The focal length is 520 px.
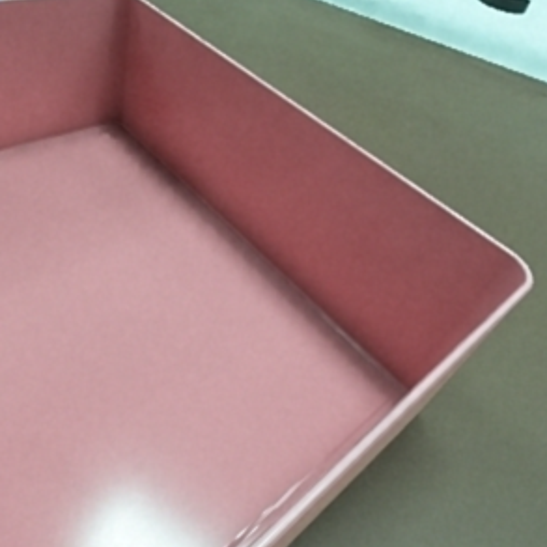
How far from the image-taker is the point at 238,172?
1.079ft

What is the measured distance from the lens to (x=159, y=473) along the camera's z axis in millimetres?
239

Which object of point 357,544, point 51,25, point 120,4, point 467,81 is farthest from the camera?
point 467,81

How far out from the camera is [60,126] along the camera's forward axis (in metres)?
0.375

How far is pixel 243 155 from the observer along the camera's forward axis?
31.9 cm

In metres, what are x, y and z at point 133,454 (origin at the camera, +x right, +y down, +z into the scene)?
(-0.064, 0.079, 0.241)

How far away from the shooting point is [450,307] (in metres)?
0.258

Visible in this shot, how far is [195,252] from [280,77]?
0.283 metres

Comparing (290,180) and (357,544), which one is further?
(290,180)

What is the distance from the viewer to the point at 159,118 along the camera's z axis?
368mm

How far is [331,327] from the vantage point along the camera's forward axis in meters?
0.318

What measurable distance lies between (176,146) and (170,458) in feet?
0.702

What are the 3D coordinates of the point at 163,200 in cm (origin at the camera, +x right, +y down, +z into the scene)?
(-7.8, -5.2, 35.7)

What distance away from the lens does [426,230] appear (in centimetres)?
24.9

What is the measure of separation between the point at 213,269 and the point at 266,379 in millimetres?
79

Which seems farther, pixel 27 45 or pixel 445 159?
pixel 445 159

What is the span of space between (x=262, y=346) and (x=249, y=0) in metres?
0.551
